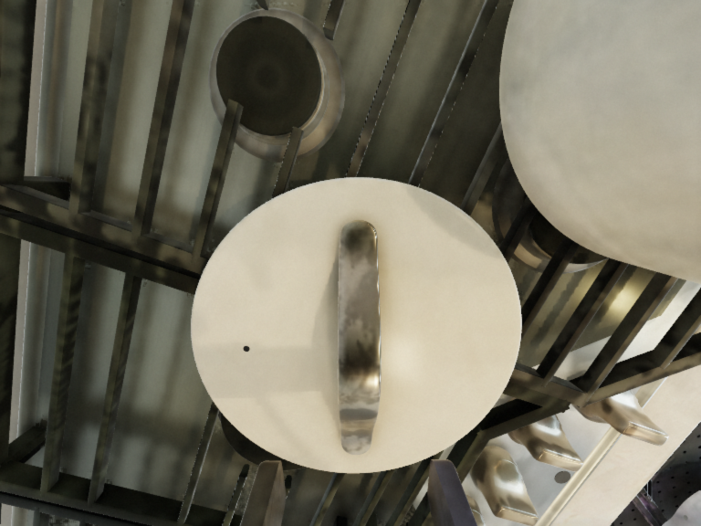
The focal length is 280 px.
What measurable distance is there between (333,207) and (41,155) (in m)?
0.208

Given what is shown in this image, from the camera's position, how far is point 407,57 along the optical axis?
17.6 centimetres

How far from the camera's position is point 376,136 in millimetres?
188

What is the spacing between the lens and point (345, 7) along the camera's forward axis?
16.9 centimetres

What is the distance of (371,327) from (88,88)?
188mm

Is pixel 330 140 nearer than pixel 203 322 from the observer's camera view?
No

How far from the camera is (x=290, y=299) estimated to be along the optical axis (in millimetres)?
160

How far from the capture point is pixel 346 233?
0.146 meters

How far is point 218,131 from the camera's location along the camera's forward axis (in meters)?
0.186

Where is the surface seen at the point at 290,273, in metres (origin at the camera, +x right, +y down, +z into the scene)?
(-0.034, 0.006, 0.156)

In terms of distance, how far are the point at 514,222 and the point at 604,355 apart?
120 mm

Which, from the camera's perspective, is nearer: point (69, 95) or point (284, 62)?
point (284, 62)

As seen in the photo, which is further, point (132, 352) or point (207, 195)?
point (132, 352)

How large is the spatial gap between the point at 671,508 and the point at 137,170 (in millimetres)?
945

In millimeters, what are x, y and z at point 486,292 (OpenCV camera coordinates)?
(79, 17, 161)

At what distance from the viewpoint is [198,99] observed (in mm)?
181

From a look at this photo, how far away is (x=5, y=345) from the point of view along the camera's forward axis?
0.187 meters
